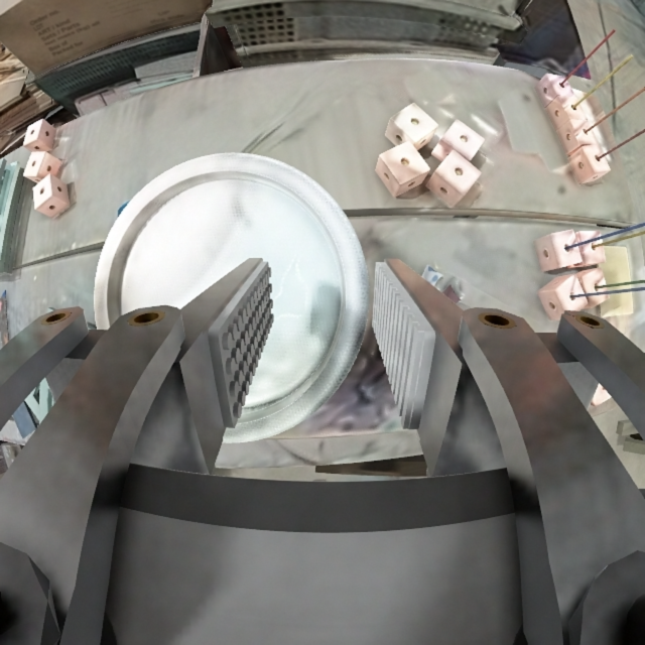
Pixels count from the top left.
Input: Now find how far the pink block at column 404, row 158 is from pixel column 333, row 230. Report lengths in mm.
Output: 142 millimeters
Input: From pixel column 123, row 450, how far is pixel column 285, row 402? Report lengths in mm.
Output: 122 millimeters
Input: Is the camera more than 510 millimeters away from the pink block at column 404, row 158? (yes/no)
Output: No
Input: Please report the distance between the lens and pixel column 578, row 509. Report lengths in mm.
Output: 15 millimeters
